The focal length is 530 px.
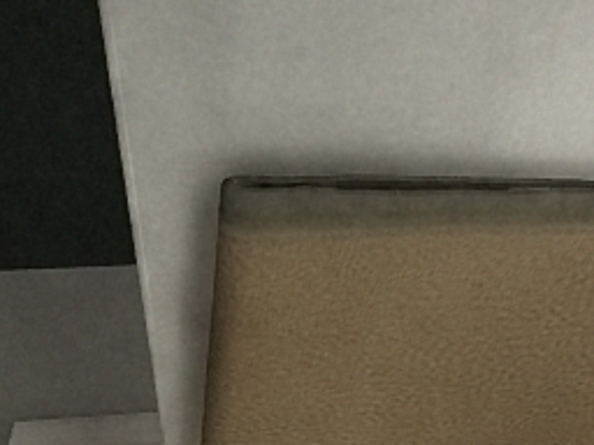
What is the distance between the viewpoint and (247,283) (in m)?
0.14

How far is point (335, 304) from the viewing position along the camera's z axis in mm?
154

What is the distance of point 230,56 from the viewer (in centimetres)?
11.3

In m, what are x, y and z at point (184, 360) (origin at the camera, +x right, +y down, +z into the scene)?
(-0.039, 0.042, 0.179)

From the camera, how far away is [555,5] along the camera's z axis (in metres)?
0.12

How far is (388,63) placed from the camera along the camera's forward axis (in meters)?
0.12

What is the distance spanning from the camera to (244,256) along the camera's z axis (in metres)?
0.13

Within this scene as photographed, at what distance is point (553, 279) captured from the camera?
16.8cm

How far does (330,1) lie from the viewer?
10.9cm

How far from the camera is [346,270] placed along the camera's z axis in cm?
14.7
